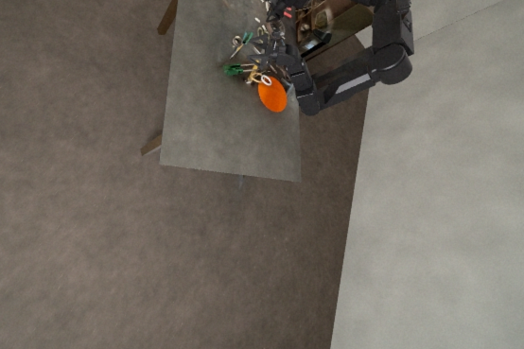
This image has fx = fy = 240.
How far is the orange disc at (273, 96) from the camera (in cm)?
125.4
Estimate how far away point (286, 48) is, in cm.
97.2
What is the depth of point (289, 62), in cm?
96.0
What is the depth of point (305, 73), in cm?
101.4
